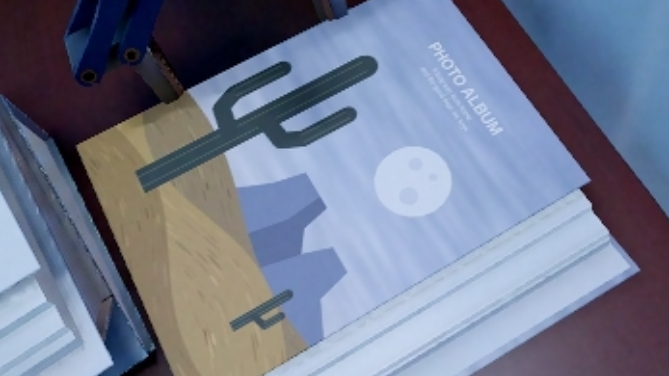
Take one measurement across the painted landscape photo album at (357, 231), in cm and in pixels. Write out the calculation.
Actual size ≈ 17.6 cm
Edge pixels: (156, 332), (554, 133)
Size in pixels = sqrt((554 - 156)^2 + (332 - 133)^2) = 445 px
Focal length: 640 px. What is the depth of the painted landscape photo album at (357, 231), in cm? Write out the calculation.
Distance = focal length * actual size / size in pixels = 640 * 17.6 / 445 = 25.3 cm
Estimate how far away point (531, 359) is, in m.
0.25
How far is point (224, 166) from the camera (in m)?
0.27
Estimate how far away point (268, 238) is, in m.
0.26
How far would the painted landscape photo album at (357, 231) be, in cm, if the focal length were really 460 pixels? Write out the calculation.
Distance = focal length * actual size / size in pixels = 460 * 17.6 / 445 = 18.2 cm
